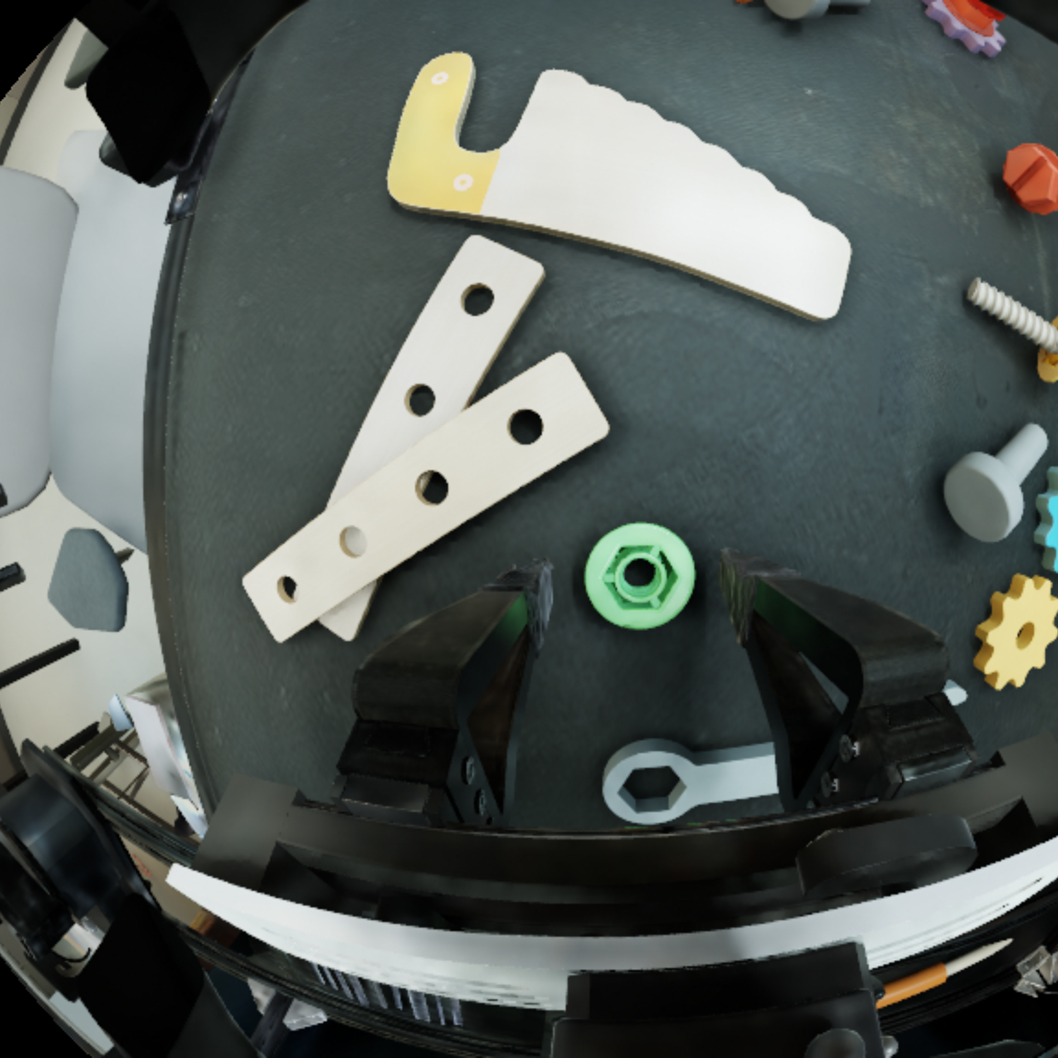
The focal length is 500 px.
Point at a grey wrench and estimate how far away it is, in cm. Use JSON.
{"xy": [706, 783], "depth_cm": 16.9}
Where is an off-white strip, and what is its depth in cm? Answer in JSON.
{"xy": [465, 438], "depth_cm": 15.0}
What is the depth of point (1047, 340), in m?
0.121
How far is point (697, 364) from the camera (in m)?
0.152
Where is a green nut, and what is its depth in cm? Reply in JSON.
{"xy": [643, 614], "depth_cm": 15.4}
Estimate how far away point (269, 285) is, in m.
0.153
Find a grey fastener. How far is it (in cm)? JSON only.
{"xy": [976, 500], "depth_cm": 13.5}
